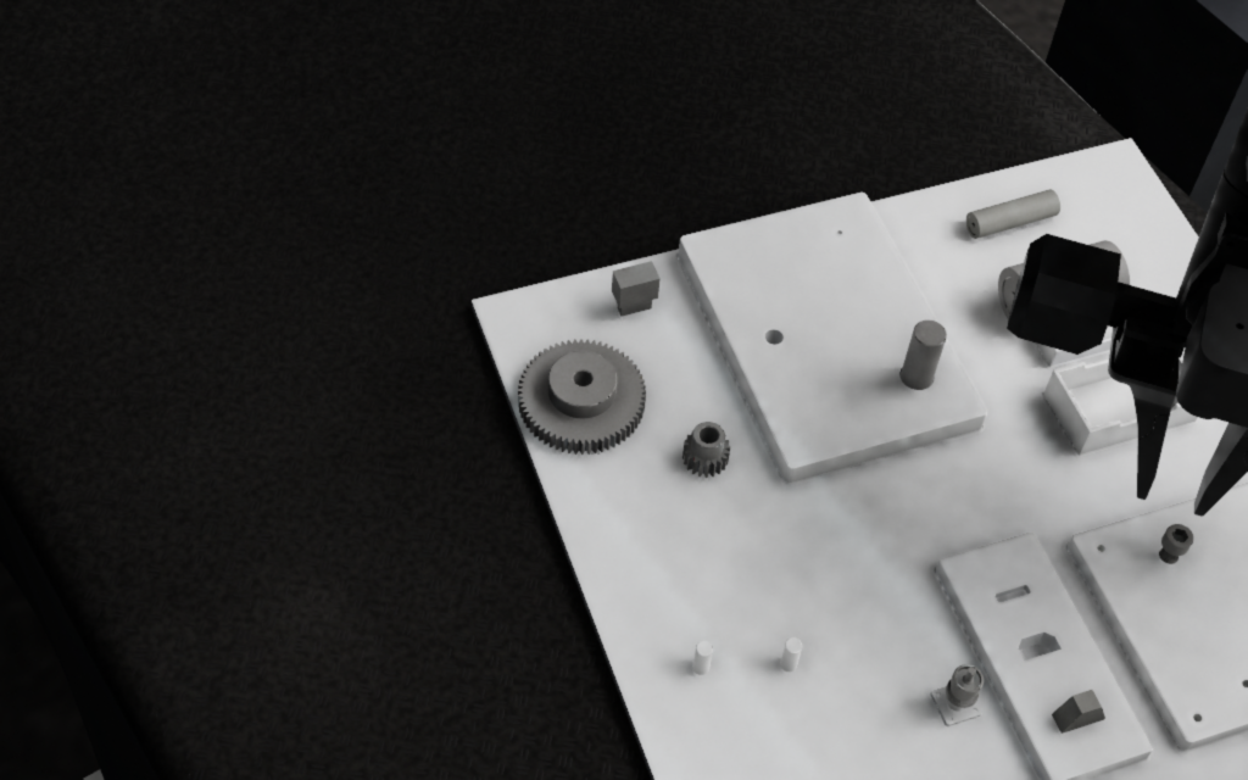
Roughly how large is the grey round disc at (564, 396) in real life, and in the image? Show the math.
Real span ≈ 6.2 cm
Edge pixels: (518, 396), (645, 396)
Span in the image = 645 − 518 = 127 px
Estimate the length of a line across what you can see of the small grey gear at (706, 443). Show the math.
Real span ≈ 2.7 cm
Edge pixels: (706, 421), (706, 477)
Span in the image = 477 − 421 = 56 px
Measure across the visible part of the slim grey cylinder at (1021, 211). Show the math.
Real span ≈ 5.1 cm
Edge pixels: (966, 227), (1059, 201)
Span in the image = √((1059 − 966)² + (227 − 201)²) = 97 px
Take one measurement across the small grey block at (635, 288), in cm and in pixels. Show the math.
Real span ≈ 2.4 cm
Edge pixels: (613, 294), (659, 282)
Span in the image = √((659 − 613)² + (294 − 282)²) = 48 px
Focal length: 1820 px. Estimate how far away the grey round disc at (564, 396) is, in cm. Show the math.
Depth = focal length × real span ÷ span in the image = 1820 × 6.2 ÷ 127 = 88.9 cm
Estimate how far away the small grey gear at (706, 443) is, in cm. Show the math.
Depth = focal length × real span ÷ span in the image = 1820 × 2.7 ÷ 56 = 87.8 cm
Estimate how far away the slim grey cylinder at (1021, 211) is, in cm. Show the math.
Depth = focal length × real span ÷ span in the image = 1820 × 5.1 ÷ 97 = 95.7 cm
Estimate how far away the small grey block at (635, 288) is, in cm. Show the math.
Depth = focal length × real span ÷ span in the image = 1820 × 2.4 ÷ 48 = 91.0 cm
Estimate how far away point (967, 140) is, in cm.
101.8
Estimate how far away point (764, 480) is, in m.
0.873
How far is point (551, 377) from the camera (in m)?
0.878
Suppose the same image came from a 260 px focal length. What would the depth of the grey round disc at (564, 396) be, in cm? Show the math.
Depth = focal length × real span ÷ span in the image = 260 × 6.2 ÷ 127 = 12.7 cm
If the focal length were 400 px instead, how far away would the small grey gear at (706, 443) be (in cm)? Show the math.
Depth = focal length × real span ÷ span in the image = 400 × 2.7 ÷ 56 = 19.3 cm
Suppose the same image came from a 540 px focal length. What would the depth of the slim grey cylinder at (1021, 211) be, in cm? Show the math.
Depth = focal length × real span ÷ span in the image = 540 × 5.1 ÷ 97 = 28.4 cm
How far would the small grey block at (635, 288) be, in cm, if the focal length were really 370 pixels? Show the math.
Depth = focal length × real span ÷ span in the image = 370 × 2.4 ÷ 48 = 18.5 cm
